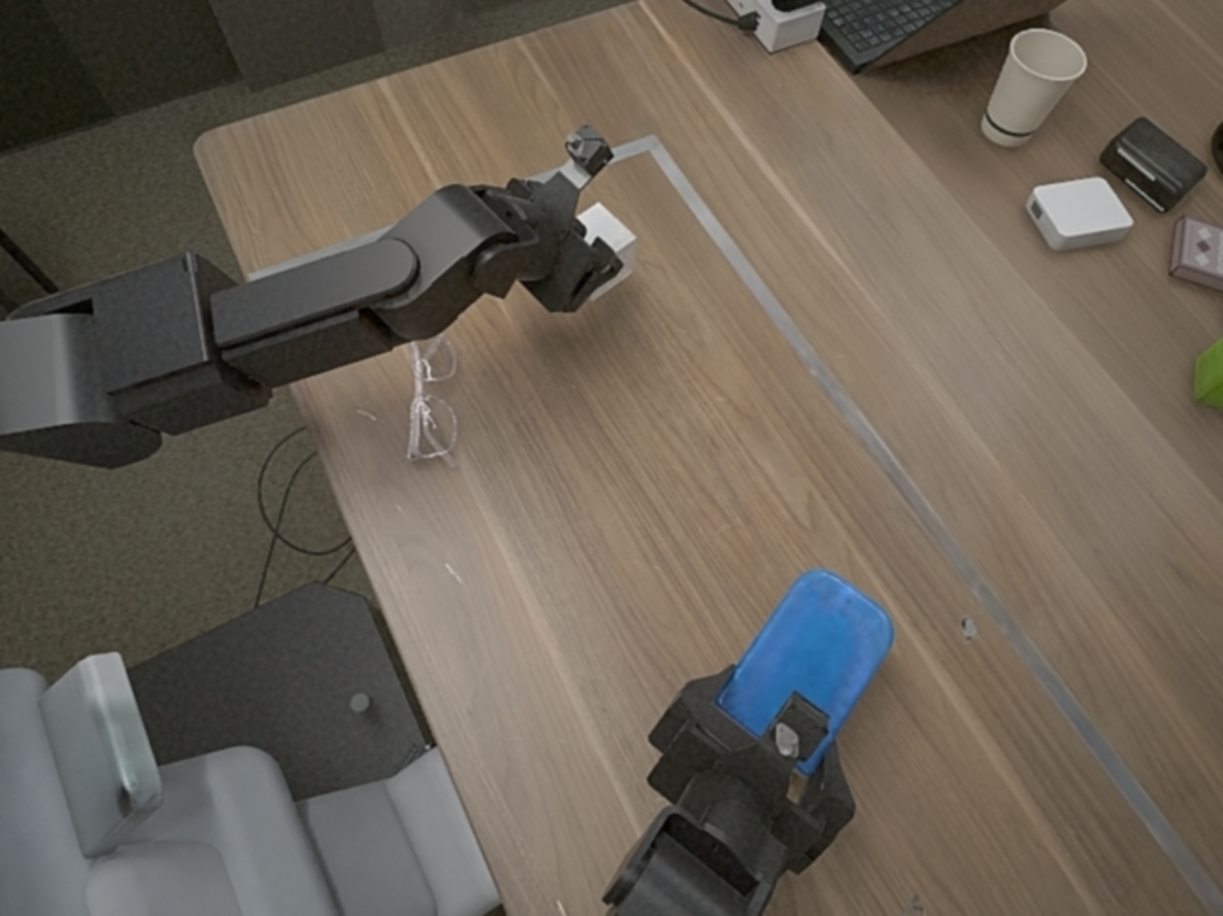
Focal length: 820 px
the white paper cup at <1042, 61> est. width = 75 millimetres.
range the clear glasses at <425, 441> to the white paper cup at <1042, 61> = 854 millimetres.
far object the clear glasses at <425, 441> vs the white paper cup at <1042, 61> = The white paper cup.
